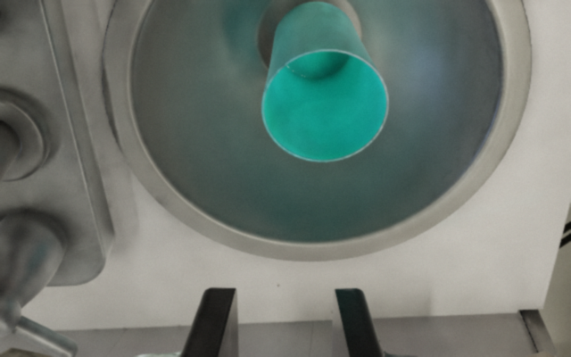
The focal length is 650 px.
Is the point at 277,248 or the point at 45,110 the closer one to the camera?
the point at 45,110

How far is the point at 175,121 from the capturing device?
288 mm

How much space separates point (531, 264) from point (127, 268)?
0.621 ft

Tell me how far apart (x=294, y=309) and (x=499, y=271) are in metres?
0.099

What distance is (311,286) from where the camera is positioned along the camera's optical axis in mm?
313

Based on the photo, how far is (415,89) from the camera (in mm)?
304

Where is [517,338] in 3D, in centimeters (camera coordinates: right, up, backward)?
(11.0, -7.6, -31.1)

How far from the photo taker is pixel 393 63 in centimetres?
30.7

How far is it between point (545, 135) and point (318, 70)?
0.107 metres

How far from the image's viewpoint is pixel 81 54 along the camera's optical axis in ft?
0.805

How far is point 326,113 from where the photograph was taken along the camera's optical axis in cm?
28.9

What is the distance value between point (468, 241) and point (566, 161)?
0.180 ft

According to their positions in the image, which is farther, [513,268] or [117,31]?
[513,268]

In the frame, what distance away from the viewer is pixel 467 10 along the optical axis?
25.8 cm

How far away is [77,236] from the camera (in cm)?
27.3

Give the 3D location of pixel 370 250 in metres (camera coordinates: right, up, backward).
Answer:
(0.039, -0.033, -0.297)

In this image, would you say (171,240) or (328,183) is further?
(328,183)
